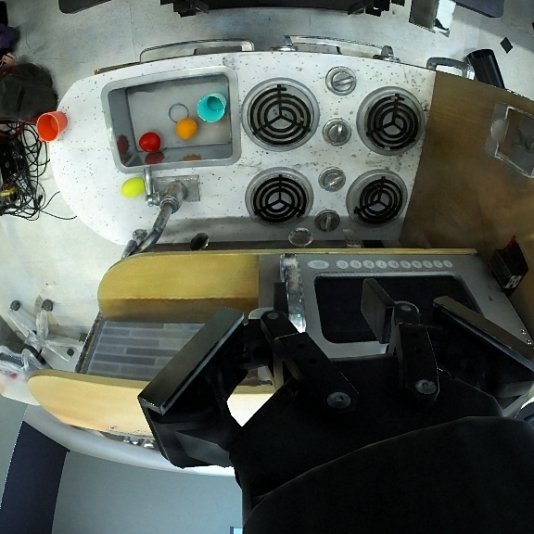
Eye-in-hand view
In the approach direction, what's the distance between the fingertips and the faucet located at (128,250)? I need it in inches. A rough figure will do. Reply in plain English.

The approach-axis offset between the TCP and the faucet located at (128,250) is 11in.

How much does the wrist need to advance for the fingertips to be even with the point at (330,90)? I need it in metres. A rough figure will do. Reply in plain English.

Counting only the direction the gripper points, the point at (330,90) is ahead of the jaw tips by 0.35m.

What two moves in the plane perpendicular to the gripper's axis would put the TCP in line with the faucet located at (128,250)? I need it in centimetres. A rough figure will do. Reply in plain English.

The in-plane displacement from the gripper axis to the faucet located at (128,250) amounts to 27cm left and 6cm down.

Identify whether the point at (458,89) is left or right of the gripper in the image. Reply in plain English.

Relative to the gripper, the point at (458,89) is on the right.

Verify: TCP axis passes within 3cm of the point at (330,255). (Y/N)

N

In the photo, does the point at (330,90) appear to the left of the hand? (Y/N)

N

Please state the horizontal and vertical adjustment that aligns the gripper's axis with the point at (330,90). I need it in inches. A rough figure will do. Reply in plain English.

Aligning the claw with the point at (330,90) in the gripper's frame takes 3in right and 8in up.

